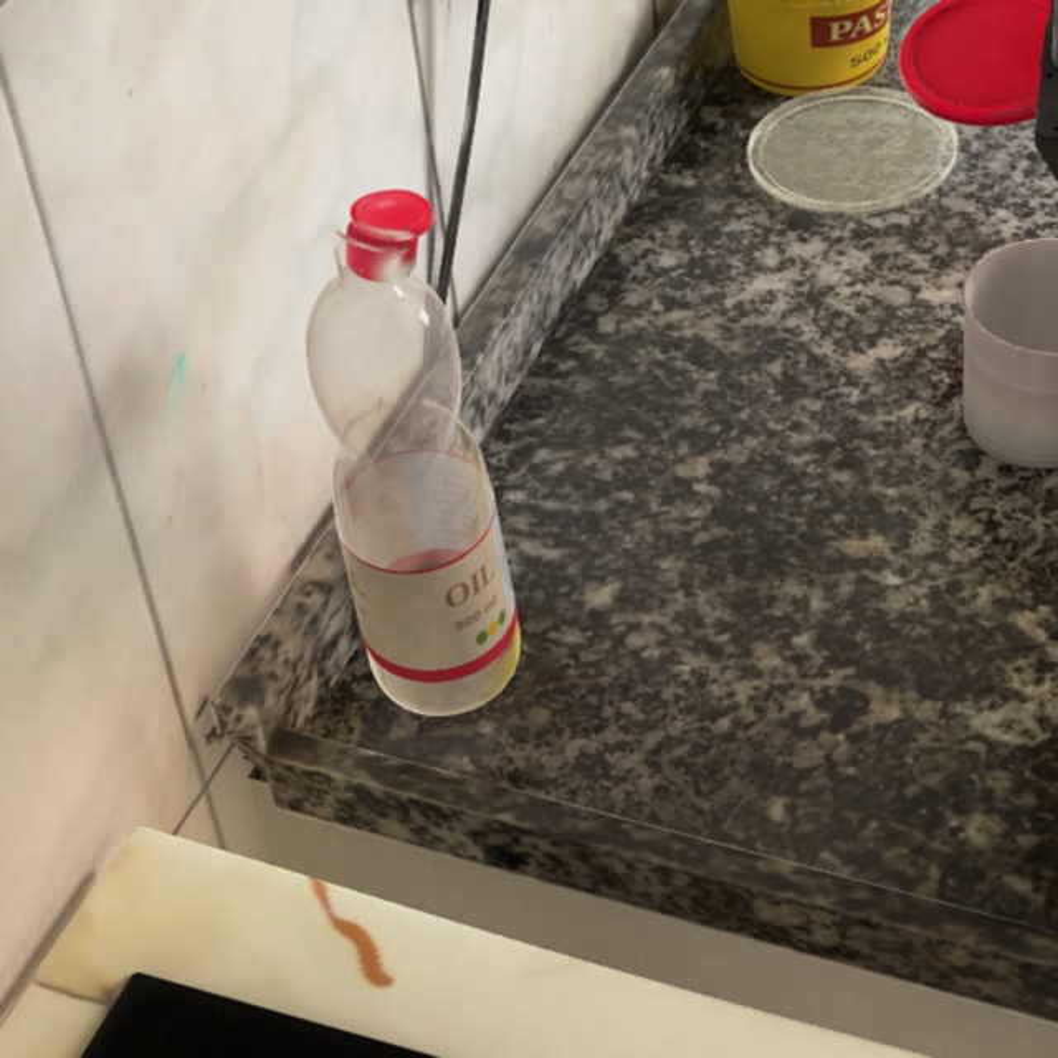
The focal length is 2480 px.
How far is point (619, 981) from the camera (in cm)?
106.4
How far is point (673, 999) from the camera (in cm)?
105.5
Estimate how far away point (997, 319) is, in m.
1.372
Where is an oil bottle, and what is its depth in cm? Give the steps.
Pixel: (384, 500)
Edges: (332, 470), (474, 439)
Apparent span = √((474 − 332)² + (470 − 439)²) = 145 px
Actual span ≈ 6.9 cm
Depth = focal length × actual span ÷ apparent span = 2480 × 6.9 ÷ 145 = 118.0 cm
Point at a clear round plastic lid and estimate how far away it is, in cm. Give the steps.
Pixel: (809, 152)
Edges: (747, 150), (957, 150)
Apparent span = 957 − 747 = 210 px
Actual span ≈ 13.2 cm
Depth = focal length × actual span ÷ apparent span = 2480 × 13.2 ÷ 210 = 155.9 cm
